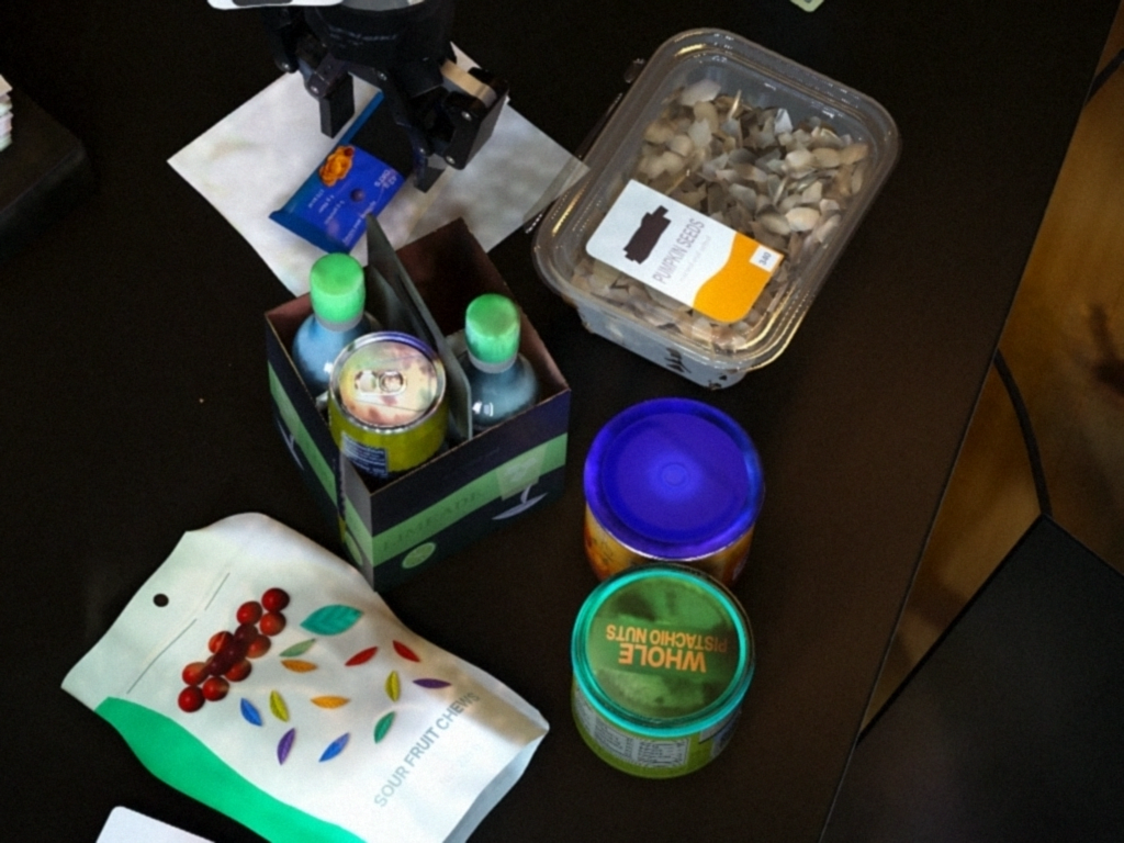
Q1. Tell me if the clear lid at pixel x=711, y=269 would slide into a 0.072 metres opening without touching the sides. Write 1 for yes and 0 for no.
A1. 0

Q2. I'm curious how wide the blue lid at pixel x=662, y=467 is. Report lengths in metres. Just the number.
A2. 0.09

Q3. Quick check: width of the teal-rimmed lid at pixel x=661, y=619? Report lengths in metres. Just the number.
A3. 0.09

